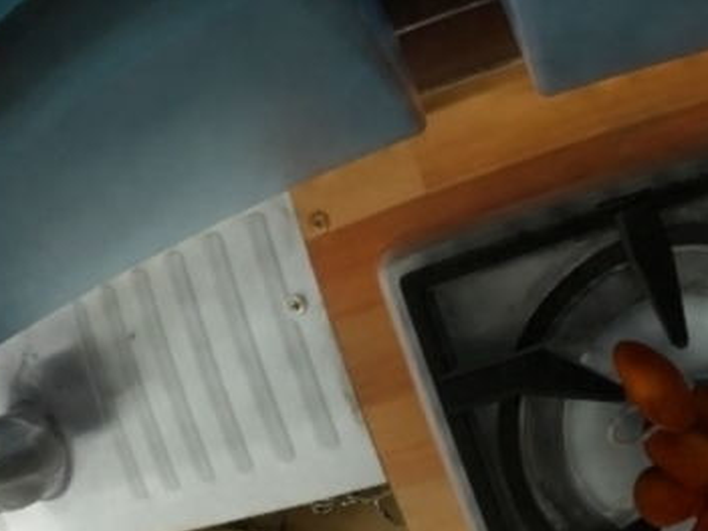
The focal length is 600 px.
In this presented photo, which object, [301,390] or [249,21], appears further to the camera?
[301,390]

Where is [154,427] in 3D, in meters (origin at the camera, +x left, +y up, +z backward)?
(0.081, -0.061, -0.224)

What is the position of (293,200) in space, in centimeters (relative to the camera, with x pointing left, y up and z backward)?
(2.1, 2.2, -20.5)

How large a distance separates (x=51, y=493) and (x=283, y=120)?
233 millimetres

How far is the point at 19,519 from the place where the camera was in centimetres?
25.2

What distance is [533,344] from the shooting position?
6.09 inches

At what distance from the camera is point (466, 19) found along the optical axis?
14.2cm

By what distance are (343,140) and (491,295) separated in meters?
0.076

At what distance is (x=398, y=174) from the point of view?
7.63 inches

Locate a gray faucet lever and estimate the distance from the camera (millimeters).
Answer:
(9, 447), 171 millimeters

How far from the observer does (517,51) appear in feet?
0.562

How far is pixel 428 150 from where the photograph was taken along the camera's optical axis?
0.191 meters

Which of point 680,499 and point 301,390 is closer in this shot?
point 680,499

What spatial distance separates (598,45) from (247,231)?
14.6cm

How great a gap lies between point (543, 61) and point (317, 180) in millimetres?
118

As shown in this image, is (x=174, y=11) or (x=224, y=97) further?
(x=224, y=97)

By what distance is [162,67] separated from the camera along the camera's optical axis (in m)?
0.052

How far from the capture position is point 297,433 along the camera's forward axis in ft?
0.668
